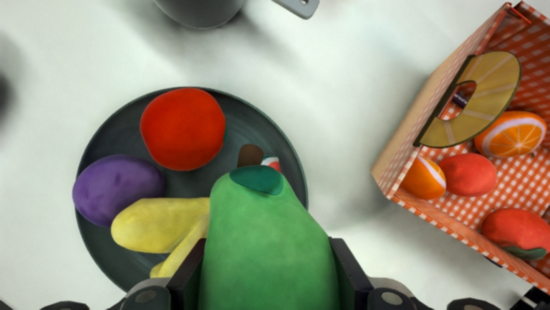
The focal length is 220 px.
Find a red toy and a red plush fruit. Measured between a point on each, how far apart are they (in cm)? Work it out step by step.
Red toy: at (513, 237), depth ≈ 24.6 cm
Red plush fruit: at (475, 171), depth ≈ 22.8 cm
Gap across the image ≈ 9.4 cm
Depth gap = 24.6 − 22.8 = 1.8 cm
Distance = √(gap across the image² + depth gap²) = √(9.4² + 1.8²) = 9.6 cm
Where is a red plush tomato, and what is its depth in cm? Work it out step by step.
Position in the image: (170, 136)
Opposite edges: (146, 147), (221, 110)
Span in pixels = √((221 − 146)² + (147 − 110)²) = 84 px
Actual span ≈ 7.3 cm
Depth = focal length × actual span ÷ span in pixels = 220 × 7.3 ÷ 84 = 19.1 cm
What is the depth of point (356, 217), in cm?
28.3
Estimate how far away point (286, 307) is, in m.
0.071
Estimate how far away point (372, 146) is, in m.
0.275
